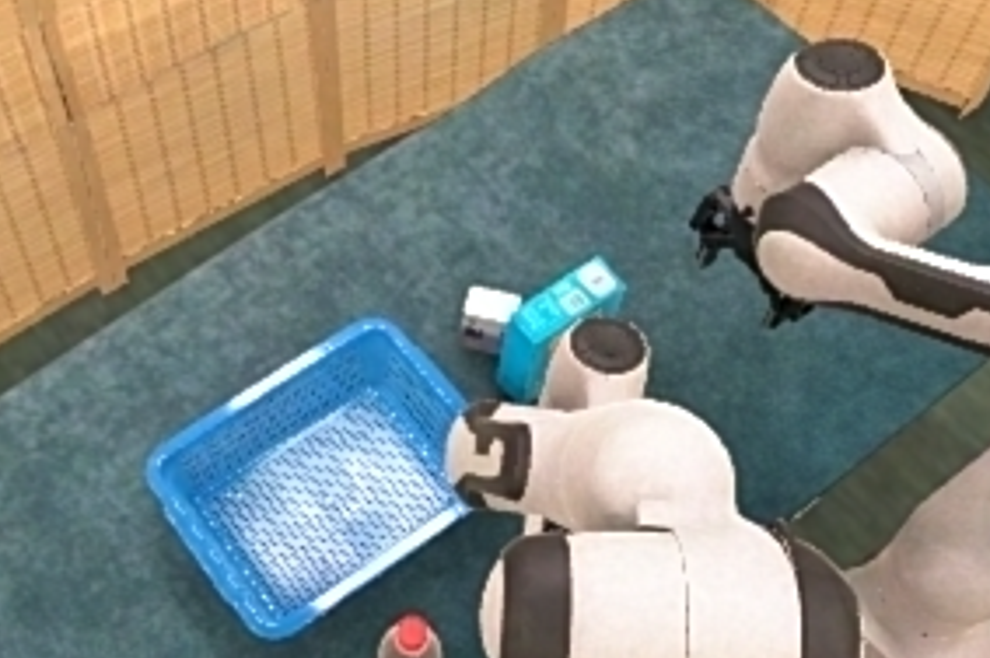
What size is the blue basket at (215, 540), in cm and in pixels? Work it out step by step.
Real size ≈ 35.5 cm
Edge pixels: (196, 559), (454, 387)
Size in pixels = sqrt((454 - 196)^2 + (559 - 387)^2) = 310 px
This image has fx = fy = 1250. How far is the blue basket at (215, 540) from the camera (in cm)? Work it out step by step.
Distance from the camera = focal length * real size / size in pixels = 1250 * 35.5 / 310 = 143.1 cm
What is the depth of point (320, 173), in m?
2.650
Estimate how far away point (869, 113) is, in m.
0.985
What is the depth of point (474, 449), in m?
1.056
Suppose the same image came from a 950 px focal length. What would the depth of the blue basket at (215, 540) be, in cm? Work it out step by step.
Distance from the camera = focal length * real size / size in pixels = 950 * 35.5 / 310 = 108.8 cm
